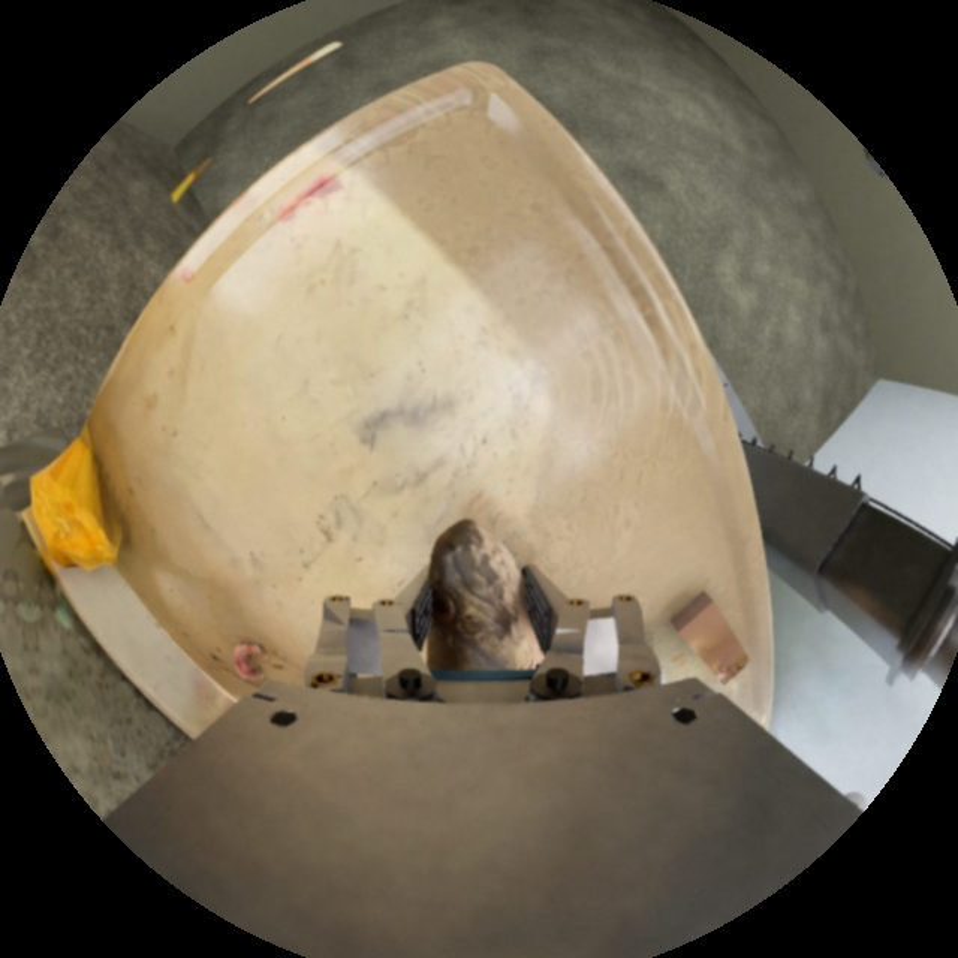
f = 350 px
Q: Tell me how much farther the gripper must advance to line up with the brown rectangular block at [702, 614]. A rough figure will do.
A: 5 cm
Q: lateral offset of the brown rectangular block from the gripper fingers? A rough figure will do.
A: right 19 cm
Q: What is the up/down distance the TCP must travel in the tool frame to align with the brown rectangular block? A rough figure will do.
A: down 5 cm
